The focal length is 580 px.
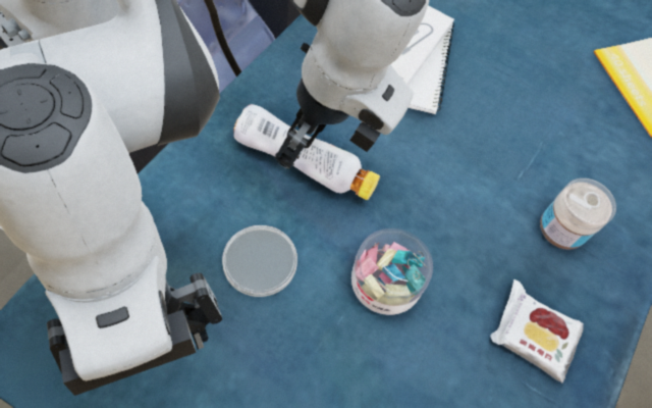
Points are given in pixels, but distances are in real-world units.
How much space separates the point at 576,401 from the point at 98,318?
0.60m

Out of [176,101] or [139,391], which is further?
[139,391]

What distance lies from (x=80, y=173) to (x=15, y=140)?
0.04 m

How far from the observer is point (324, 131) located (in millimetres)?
898

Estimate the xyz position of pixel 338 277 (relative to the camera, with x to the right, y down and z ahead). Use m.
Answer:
(0.017, 0.100, 0.781)

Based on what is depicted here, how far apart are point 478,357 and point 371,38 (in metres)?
0.43

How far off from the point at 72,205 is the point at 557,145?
79.1cm

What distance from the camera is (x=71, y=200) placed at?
0.33 metres

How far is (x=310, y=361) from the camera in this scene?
723 mm

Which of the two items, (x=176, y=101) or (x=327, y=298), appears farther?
(x=327, y=298)

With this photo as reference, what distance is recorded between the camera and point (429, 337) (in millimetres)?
752

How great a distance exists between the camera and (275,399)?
0.70 meters

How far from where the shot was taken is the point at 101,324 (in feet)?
1.29

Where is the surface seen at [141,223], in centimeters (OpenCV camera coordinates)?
(-12.8, 1.4, 40.1)

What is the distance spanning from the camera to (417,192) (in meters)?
0.86

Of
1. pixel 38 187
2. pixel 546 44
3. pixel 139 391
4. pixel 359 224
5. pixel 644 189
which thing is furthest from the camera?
pixel 546 44

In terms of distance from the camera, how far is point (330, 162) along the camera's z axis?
2.630ft
